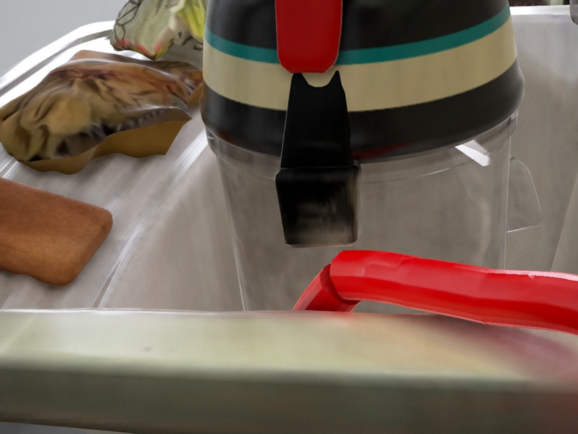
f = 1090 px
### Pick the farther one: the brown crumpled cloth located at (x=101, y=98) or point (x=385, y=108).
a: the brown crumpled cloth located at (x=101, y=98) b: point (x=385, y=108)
a

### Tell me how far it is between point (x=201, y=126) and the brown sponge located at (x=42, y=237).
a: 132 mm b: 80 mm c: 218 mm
c

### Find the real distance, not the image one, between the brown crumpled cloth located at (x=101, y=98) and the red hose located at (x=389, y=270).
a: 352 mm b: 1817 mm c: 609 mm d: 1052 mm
a

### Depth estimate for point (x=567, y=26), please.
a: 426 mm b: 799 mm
b

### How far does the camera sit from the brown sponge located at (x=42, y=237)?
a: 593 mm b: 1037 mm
a

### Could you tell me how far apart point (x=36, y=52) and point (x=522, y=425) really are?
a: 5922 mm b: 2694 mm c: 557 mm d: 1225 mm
c

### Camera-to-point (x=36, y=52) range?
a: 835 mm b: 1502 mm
a

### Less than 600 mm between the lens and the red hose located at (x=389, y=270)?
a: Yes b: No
a

